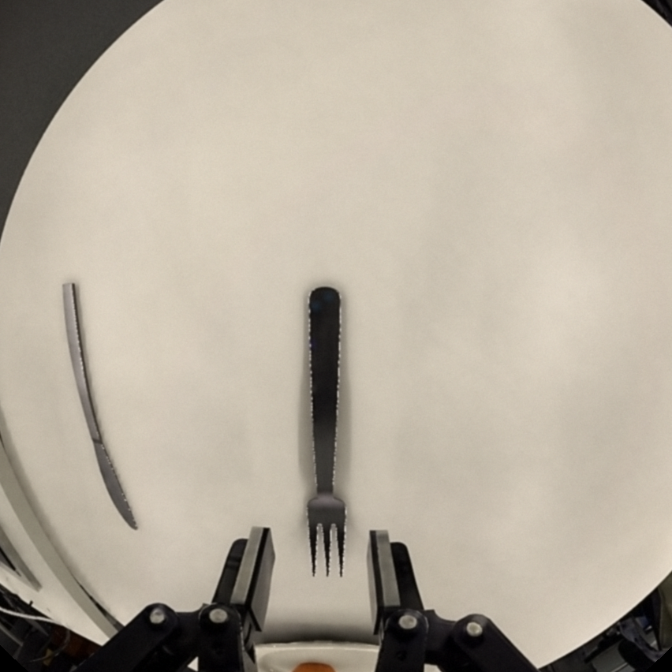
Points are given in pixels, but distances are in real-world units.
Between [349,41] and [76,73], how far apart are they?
145.6cm

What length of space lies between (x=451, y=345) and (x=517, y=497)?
0.459 ft

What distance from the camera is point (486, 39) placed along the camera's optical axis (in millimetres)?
124

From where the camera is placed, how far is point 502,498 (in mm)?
196

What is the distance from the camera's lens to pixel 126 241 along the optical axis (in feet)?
0.507

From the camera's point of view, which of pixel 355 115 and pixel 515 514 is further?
pixel 515 514

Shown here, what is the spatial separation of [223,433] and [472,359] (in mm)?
151

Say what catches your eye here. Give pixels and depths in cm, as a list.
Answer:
- fork (325, 322): 16.2 cm
- knife (121, 498): 19.6 cm

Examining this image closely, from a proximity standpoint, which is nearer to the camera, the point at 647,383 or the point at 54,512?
the point at 647,383

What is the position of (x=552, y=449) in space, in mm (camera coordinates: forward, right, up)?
(187, 153, -83)

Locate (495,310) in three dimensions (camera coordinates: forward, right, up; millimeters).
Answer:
(164, 88, 13)

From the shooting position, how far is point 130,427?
0.598 feet

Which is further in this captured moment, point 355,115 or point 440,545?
point 440,545

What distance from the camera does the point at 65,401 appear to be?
7.08 inches

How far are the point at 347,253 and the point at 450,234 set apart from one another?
0.055 m

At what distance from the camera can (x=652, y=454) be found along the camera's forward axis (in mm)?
197

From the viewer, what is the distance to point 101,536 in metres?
0.215

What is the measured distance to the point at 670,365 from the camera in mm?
175
